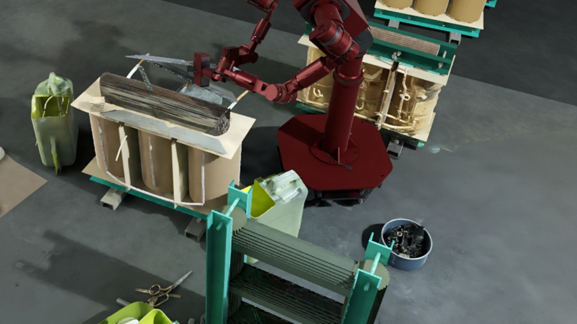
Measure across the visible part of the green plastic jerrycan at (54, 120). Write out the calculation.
True size ~ 50.6 cm
Opposite edges: (49, 79), (61, 172)
Size in pixels = sqrt((61 - 49)**2 + (172 - 79)**2) = 94 px
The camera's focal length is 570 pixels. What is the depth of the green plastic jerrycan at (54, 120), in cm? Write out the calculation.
Depth = focal length * true size / size in pixels = 570 * 50.6 / 94 = 306.8 cm
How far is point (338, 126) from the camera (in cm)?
281.3
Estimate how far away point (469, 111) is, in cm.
370.9
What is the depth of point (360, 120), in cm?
318.5
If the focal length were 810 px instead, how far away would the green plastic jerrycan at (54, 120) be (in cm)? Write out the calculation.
Depth = focal length * true size / size in pixels = 810 * 50.6 / 94 = 436.0 cm
